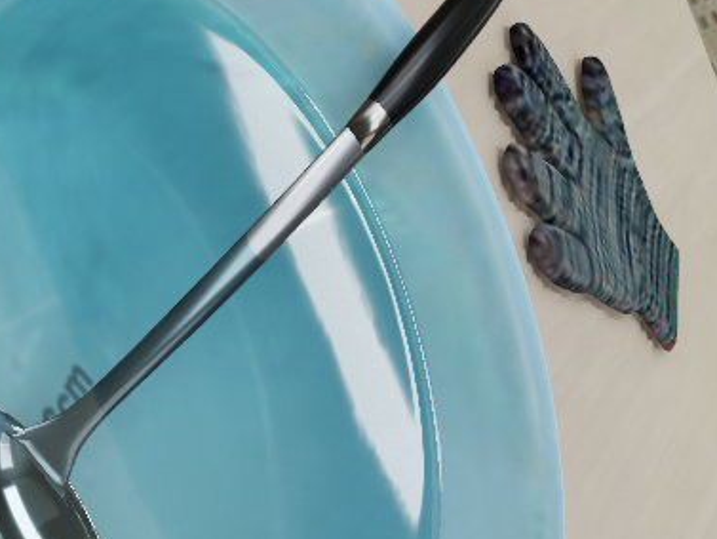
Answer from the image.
Query: Determine whether the surface at (449, 237) is located at a distance greater than 1000 millimeters from the camera. Yes or no?
Result: No.
Query: what is distance of the surface at (369, 88) to the camera
Result: Around 456 millimeters.
Query: Give the depth of the grey knitted glove seen at (598, 183) relative to the camera.
Result: Around 753 millimeters.
Query: Work out whether the silver ladle seen at (457, 25) or the surface at (522, 157) is the more distant one.
Result: The surface at (522, 157).
Query: Camera distance of the surface at (558, 237)?
Result: Around 693 millimeters.
Query: From the camera, how far is the surface at (539, 233)?
Result: Around 686 millimeters.
